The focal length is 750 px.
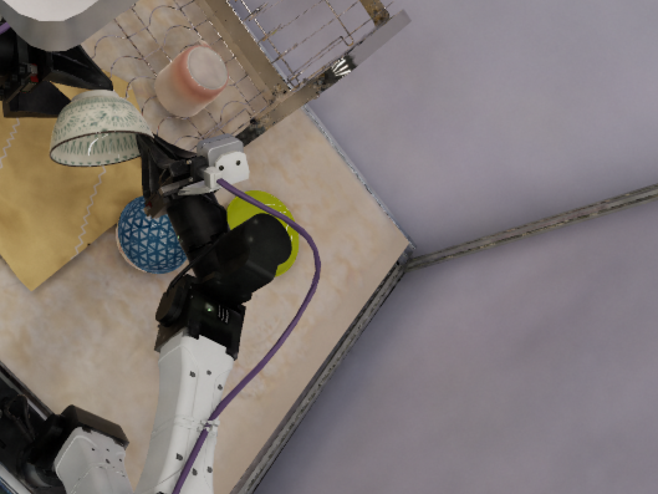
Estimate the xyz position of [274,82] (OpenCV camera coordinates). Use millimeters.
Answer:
(-66, -199, 904)

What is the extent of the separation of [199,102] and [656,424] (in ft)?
2.470

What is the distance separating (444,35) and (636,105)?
31.4cm

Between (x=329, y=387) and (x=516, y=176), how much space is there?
503 mm

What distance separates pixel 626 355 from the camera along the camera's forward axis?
927 millimetres

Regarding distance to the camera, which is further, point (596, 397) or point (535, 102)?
point (535, 102)

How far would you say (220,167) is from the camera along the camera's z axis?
0.746 meters

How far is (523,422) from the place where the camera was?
3.109 ft

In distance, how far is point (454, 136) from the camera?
52.15 inches

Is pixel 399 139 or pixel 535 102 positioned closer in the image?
pixel 535 102

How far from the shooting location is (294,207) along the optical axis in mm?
1344

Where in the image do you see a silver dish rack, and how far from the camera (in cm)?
(338, 69), 90.7 cm

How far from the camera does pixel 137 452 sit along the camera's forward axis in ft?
3.465

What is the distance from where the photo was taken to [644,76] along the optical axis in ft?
3.573

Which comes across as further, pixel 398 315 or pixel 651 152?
pixel 398 315

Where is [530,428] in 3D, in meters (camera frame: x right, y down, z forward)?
(0.247, 0.222, 0.929)

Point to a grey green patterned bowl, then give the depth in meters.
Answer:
(93,131), 0.780 meters

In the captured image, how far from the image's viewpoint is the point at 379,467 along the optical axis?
1.066 metres

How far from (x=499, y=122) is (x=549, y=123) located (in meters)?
0.084

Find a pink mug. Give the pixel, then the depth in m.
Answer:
(174, 85), 1.114 m
